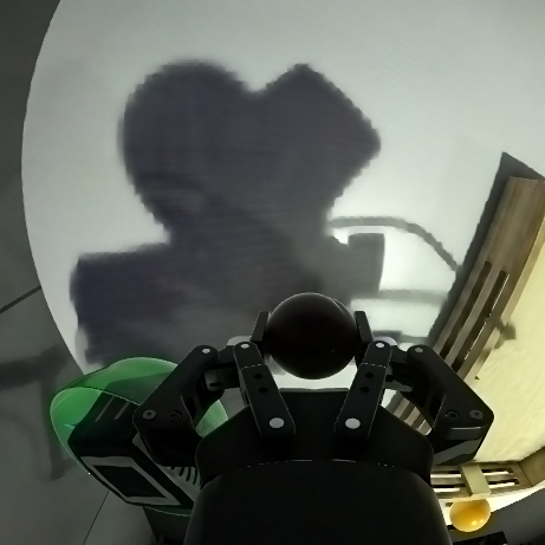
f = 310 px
I want to know how far the wooden box @ (524, 307) is from the camera.
=> 7.8 inches
From where the camera stands, is the dark purple fruit @ (329, 335) or the spot at pixel (90, 416) closer?
=> the dark purple fruit @ (329, 335)
The spot at pixel (239, 31): less than 5 inches from camera? Write 1 for yes and 0 for no.
=> 0
How much depth separates the spot at pixel (292, 137) from the spot at pixel (34, 453)?
=> 21.4 inches
How distant is the dark purple fruit @ (329, 335) from the wooden box @ (524, 307)?
=> 7.2 inches
Work out how far the spot at pixel (239, 31) is from the spot at pixel (372, 148).
=> 4.7 inches
How far off is the spot at pixel (135, 50) from whoever took this picture?
=> 6.7 inches
